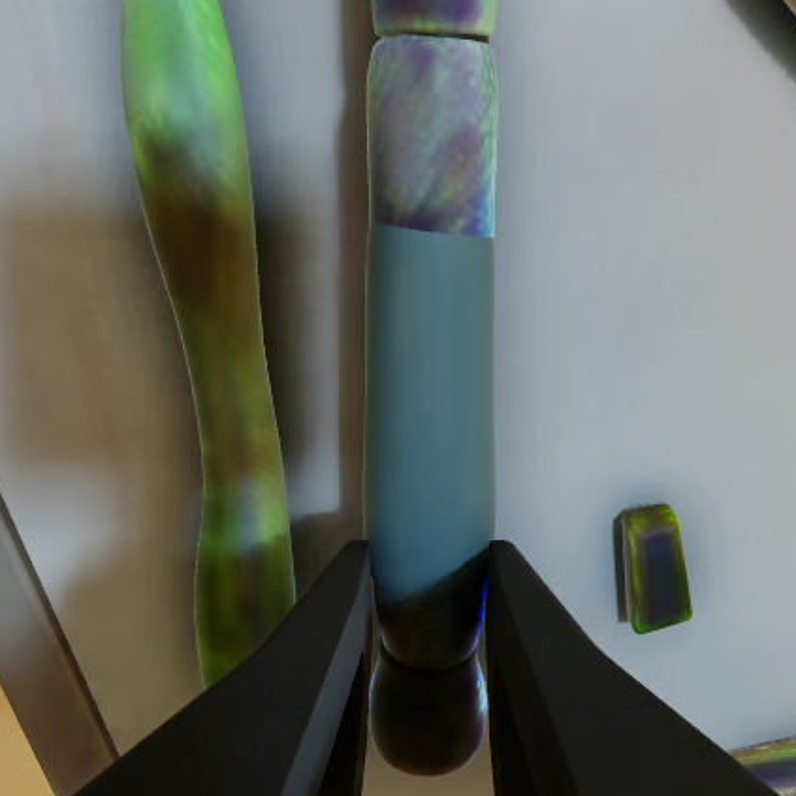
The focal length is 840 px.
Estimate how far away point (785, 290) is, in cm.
12.3
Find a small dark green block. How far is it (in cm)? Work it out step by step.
Position in the image: (655, 525)
Edge pixels: (644, 506), (662, 628)
Apparent size = sqrt((662 - 644)**2 + (628 - 506)**2) = 123 px
True size ~ 2.0 cm
Depth = focal length * true size / apparent size = 840 * 2.0 / 123 = 13.7 cm
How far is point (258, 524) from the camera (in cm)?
12.2
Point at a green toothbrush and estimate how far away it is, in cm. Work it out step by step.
Position in the image: (166, 19)
Edge pixels: (135, 177), (248, 162)
Apparent size = sqrt((248 - 135)**2 + (177 - 162)**2) = 114 px
True size ~ 1.4 cm
Depth = focal length * true size / apparent size = 840 * 1.4 / 114 = 10.3 cm
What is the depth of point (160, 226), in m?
0.11
